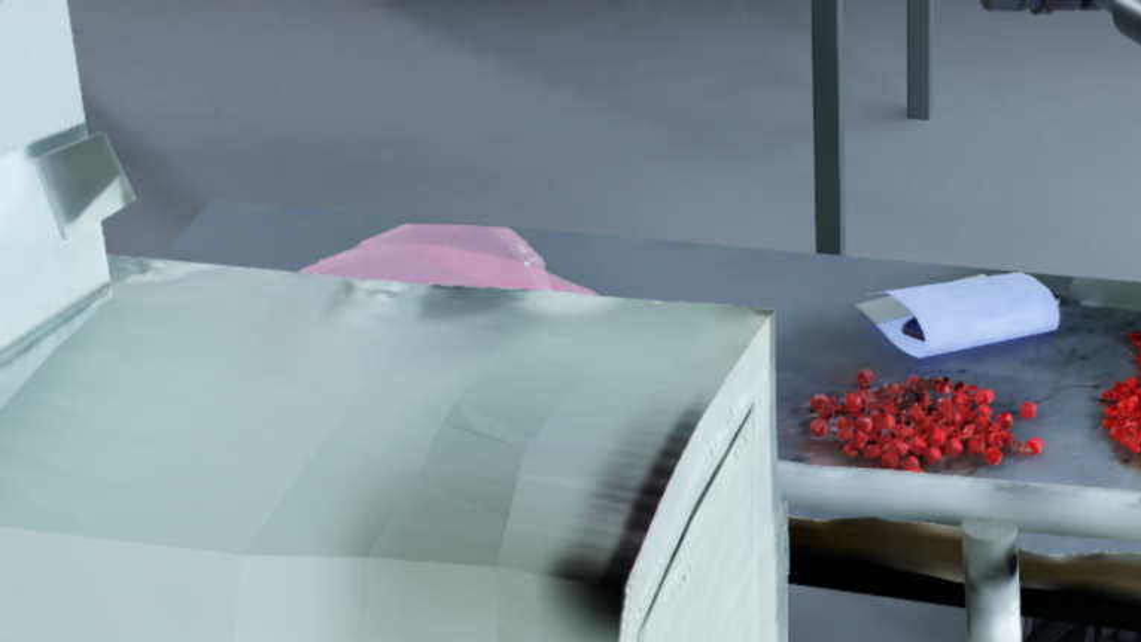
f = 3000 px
What does the white paper sheet at (986, 318) measure lengthwise? A rough figure will do. Answer: Around 0.2 metres, longest side.
Tell me the distance from the camera to the white paper sheet at (986, 318). A rough figure will do. Answer: 2.9 metres from the camera.
